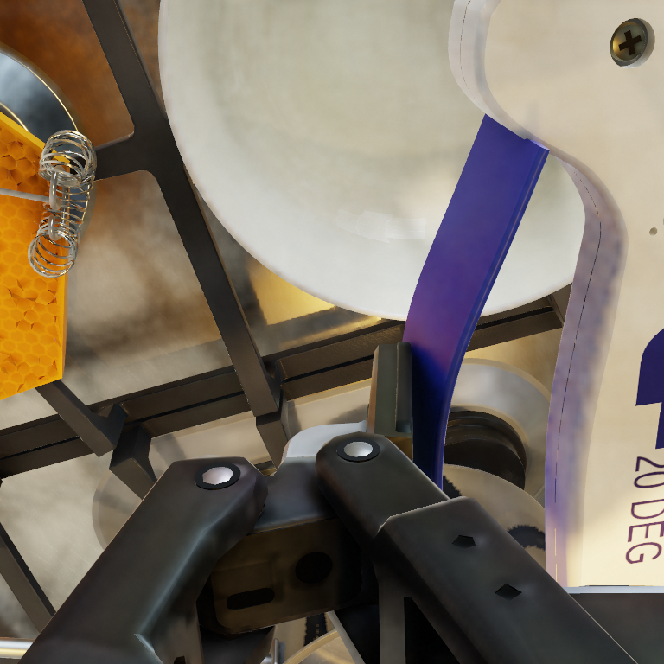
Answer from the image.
Move the jaws to point at the coiled wire utensil: how far each way? Don't use digits.
Six inches left, zero inches up
How far does the camera sit from the coiled wire utensil? Don't use digits.
Twelve inches
